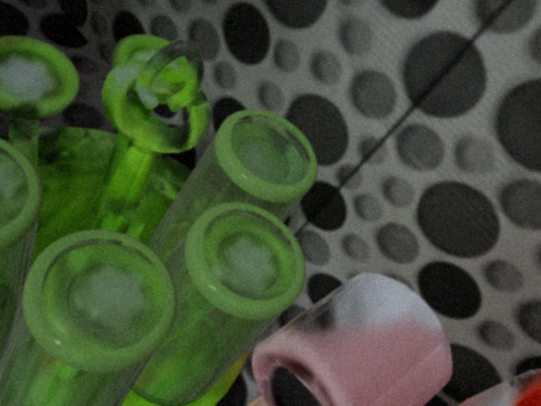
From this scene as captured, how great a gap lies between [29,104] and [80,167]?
136mm

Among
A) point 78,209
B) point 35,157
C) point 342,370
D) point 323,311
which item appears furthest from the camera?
point 78,209

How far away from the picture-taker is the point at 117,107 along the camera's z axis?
8.71 inches

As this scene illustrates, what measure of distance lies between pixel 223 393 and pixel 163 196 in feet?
0.460

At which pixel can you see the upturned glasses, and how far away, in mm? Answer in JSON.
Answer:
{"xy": [88, 311], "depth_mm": 192}

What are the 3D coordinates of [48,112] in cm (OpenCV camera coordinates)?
(-9.3, -3.8, 24.1)

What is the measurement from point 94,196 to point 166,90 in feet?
0.382

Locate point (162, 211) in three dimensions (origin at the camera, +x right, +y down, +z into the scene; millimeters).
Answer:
(-72, 6, 379)

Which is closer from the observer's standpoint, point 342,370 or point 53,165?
point 342,370

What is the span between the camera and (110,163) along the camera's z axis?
0.325m

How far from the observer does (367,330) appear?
19.9 cm

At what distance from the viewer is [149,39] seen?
29.3 cm

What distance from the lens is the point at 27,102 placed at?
23.8cm

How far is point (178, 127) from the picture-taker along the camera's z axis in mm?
229

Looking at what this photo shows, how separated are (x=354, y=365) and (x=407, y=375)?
0.020 meters

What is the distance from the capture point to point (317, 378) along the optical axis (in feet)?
0.608

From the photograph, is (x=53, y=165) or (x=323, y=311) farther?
(x=53, y=165)

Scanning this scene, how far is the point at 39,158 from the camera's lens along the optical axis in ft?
1.171
